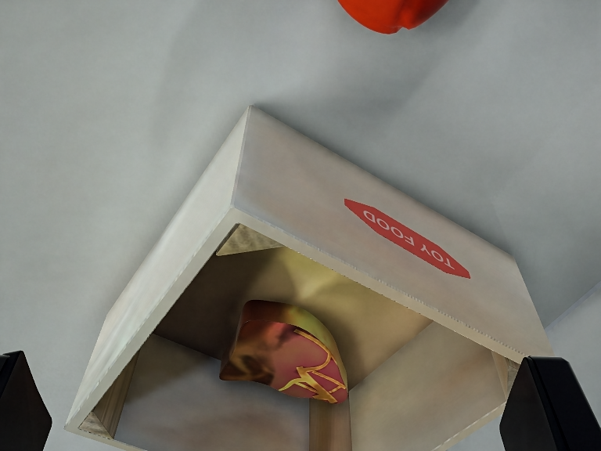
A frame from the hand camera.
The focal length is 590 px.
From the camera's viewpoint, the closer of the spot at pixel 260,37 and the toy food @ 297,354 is the spot at pixel 260,37.
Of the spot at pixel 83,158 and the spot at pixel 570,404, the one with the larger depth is the spot at pixel 83,158.
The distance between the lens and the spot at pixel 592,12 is 7.4 inches.
